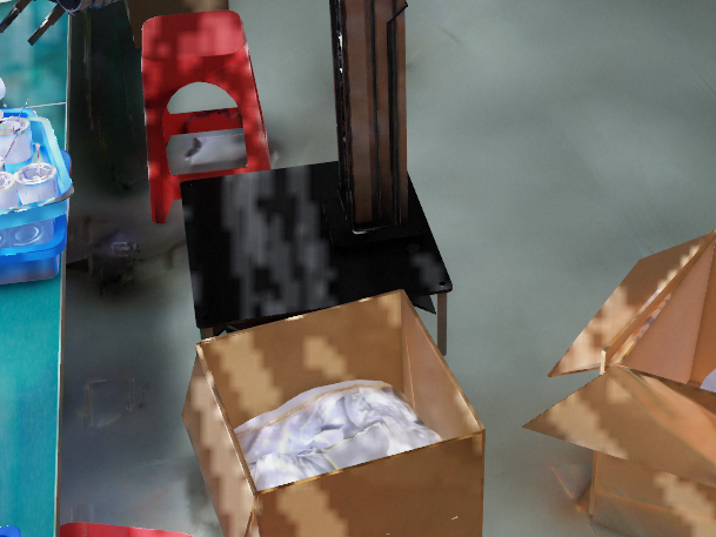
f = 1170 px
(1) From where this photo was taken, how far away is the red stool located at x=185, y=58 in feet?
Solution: 9.2 ft
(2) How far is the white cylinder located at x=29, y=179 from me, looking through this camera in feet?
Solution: 5.4 ft
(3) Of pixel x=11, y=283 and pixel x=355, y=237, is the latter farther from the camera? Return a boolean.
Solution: true
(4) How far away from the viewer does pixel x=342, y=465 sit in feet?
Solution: 6.9 ft
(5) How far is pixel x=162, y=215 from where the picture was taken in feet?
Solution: 9.9 ft
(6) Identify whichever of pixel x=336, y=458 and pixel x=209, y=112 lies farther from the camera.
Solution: pixel x=209, y=112
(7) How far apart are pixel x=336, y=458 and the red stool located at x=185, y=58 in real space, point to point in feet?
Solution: 3.8 ft
